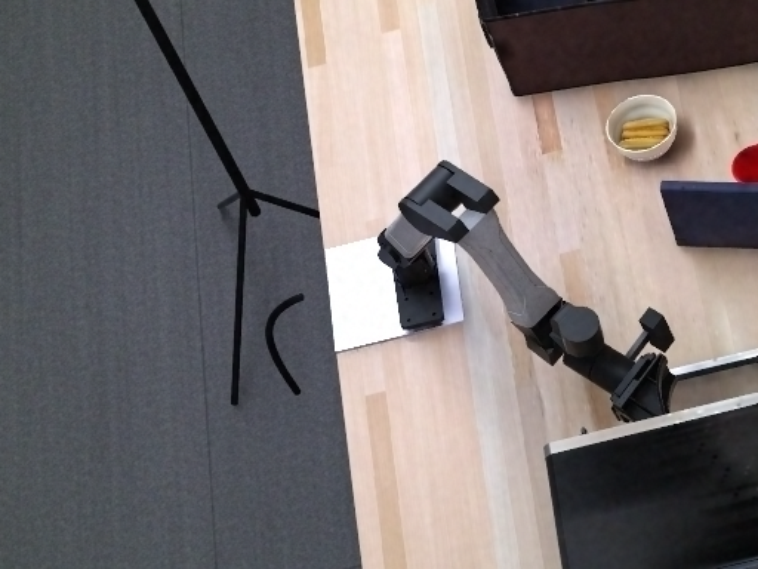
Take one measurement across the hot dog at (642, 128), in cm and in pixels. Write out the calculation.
True size ≈ 6.8 cm
Opposite edges: (624, 130), (668, 127)
Apparent size = √((668 - 624)² + (130 - 127)²) = 44 px
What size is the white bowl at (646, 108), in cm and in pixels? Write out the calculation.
True size ≈ 11.0 cm
Opposite edges: (605, 128), (676, 128)
Apparent size = 676 - 605 = 71 px
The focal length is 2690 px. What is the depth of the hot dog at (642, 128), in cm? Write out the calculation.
Distance from the camera = focal length × true size / apparent size = 2690 × 6.8 / 44 = 415.7 cm
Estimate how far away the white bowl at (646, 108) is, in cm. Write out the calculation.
Distance from the camera = focal length × true size / apparent size = 2690 × 11.0 / 71 = 416.8 cm
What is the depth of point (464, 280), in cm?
415.1
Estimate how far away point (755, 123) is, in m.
4.165
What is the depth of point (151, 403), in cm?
518.3
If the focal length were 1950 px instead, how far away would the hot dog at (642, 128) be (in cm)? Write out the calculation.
Distance from the camera = focal length × true size / apparent size = 1950 × 6.8 / 44 = 301.4 cm
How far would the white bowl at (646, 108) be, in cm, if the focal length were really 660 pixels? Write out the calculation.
Distance from the camera = focal length × true size / apparent size = 660 × 11.0 / 71 = 102.3 cm
